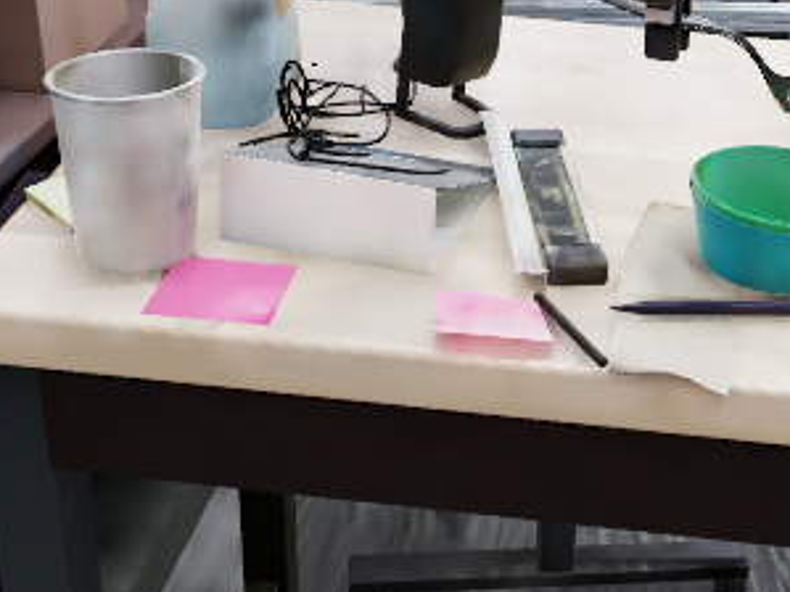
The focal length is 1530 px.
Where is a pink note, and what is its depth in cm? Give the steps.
Location: (244, 294)
Endpoints: (161, 284), (284, 295)
Span in the image = √((284 - 161)² + (295 - 284)²) = 123 px
Real span ≈ 7.7 cm
Depth = focal length · real span / span in the image = 1530 · 7.7 / 123 = 95.8 cm
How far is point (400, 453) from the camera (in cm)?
93.4
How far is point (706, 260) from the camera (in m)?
0.987
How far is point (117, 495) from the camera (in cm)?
225.2
